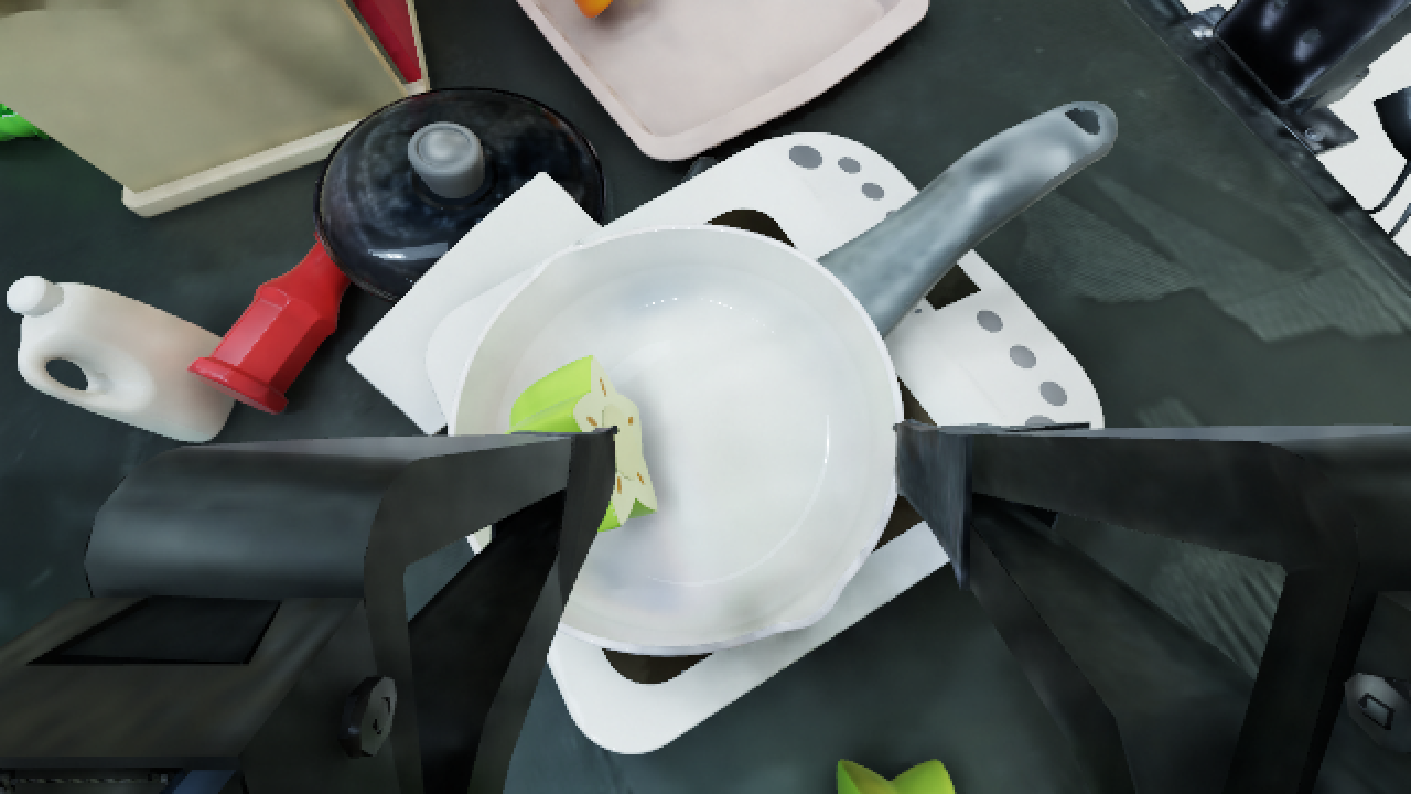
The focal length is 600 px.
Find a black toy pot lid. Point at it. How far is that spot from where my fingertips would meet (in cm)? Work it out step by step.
Where the fingertips would meet: at (755, 442), depth ≈ 12.2 cm
Black toy pot lid: at (364, 190), depth ≈ 23.8 cm
Forward = object depth − fingertip depth = 23.8 − 12.2 = 11.6 cm
Right of the fingertips ≈ -14.4 cm
Down from the fingertips ≈ -9.0 cm
Distance = √(forward² + right² + down²) = √(11.6² + (-14.4)² + (-9.0)²) = 20.6 cm
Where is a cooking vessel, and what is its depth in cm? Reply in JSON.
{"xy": [664, 312], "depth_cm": 19.3}
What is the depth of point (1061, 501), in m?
0.073
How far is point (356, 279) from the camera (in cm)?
23.0
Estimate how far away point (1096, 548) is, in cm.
19.0
